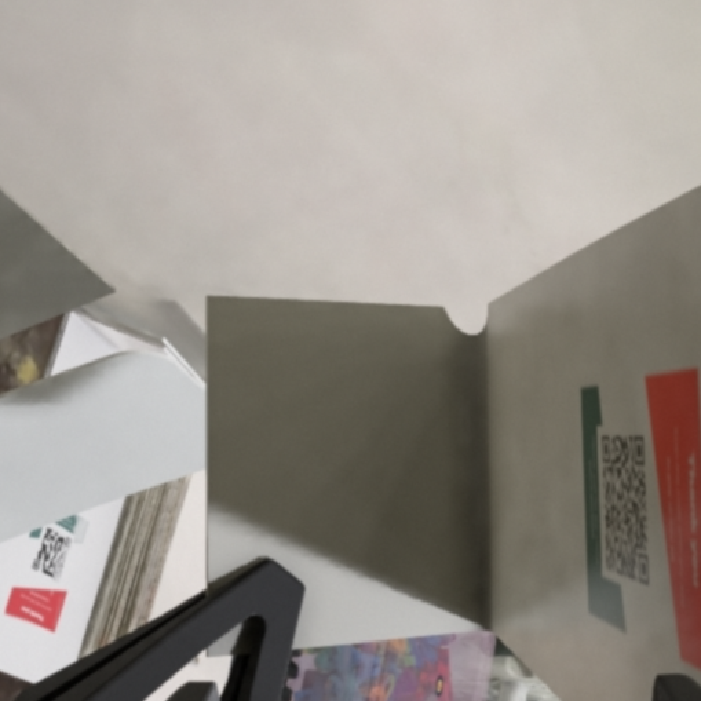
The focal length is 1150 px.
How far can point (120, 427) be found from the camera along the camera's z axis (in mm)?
492

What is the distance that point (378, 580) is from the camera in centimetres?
34.1

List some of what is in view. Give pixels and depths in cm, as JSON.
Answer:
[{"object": "folded qr stand", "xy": [625, 360], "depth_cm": 20.9}]

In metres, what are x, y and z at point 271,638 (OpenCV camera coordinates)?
(-0.022, 0.080, 0.321)

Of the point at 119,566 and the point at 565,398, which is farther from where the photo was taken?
the point at 119,566

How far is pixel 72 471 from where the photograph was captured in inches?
20.34

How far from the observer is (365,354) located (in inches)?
13.56

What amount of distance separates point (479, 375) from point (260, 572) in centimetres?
9.1

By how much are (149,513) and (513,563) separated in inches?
18.24

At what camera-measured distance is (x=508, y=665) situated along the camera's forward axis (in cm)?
124.7

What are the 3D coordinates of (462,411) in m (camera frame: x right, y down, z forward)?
(0.035, 0.019, 0.357)

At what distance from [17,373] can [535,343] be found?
447 millimetres

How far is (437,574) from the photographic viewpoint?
0.35 m

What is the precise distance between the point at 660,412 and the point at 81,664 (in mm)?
193

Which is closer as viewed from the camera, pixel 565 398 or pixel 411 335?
pixel 565 398

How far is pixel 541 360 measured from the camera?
0.28m

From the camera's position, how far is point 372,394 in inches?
13.56

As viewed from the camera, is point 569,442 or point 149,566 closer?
point 569,442
